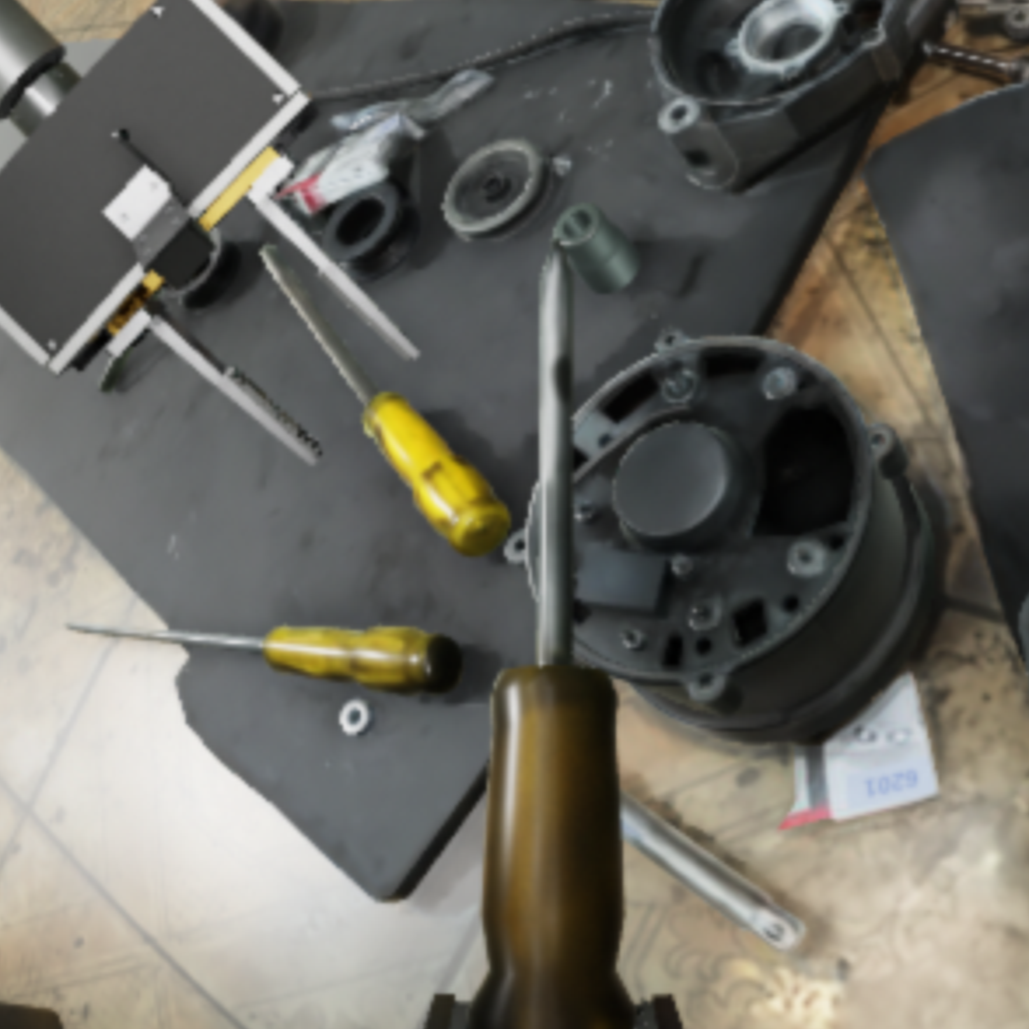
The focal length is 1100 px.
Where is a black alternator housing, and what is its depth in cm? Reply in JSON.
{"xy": [736, 607], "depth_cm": 32.2}
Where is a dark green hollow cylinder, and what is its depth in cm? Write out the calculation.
Location: (607, 253)
Edges: (562, 213), (629, 281)
Size in the image = √((629 − 562)² + (281 − 213)²) = 95 px
Real size ≈ 4.5 cm
Distance = focal length × real size ÷ size in the image = 1100 × 4.5 ÷ 95 = 52.1 cm
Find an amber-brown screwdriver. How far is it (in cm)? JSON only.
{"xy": [551, 785], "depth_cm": 16.7}
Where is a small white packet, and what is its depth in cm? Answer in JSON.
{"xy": [901, 775], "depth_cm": 34.9}
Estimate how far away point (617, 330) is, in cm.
51.0
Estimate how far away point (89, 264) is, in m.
0.428
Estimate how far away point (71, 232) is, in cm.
42.4
